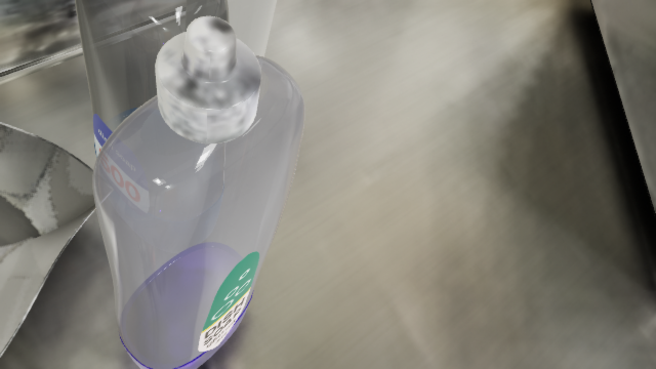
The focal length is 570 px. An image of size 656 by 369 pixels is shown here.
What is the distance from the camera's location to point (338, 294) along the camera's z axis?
41.3 cm

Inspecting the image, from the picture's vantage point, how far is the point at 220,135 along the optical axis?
0.513 feet

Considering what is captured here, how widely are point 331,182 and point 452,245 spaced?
0.11 metres

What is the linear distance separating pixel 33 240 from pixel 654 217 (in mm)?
519

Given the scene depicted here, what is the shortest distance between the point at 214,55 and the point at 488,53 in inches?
19.12

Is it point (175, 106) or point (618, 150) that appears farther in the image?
point (618, 150)

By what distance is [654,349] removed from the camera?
18.00 inches

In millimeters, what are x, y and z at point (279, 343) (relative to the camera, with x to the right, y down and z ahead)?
(-33, 109, 386)

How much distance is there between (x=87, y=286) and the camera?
1.223 feet

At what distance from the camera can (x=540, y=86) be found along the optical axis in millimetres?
570

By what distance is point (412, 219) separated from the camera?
1.505 feet

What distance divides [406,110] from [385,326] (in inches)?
7.89

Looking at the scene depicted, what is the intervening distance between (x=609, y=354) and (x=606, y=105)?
263mm

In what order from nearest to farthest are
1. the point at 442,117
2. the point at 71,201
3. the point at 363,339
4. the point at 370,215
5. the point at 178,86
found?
the point at 178,86, the point at 71,201, the point at 363,339, the point at 370,215, the point at 442,117

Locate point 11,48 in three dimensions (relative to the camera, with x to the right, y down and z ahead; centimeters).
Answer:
(-23.4, -10.0, 41.7)

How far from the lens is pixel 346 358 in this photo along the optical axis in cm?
39.3

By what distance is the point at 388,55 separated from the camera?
0.54 m

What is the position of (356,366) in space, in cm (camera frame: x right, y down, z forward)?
(2.0, 12.6, 39.1)

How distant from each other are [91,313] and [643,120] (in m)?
0.50

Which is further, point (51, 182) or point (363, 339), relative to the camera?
point (363, 339)

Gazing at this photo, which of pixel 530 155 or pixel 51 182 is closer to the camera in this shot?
pixel 51 182

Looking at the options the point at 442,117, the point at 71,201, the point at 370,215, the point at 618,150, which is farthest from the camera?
the point at 618,150

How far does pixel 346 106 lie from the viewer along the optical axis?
0.50 m
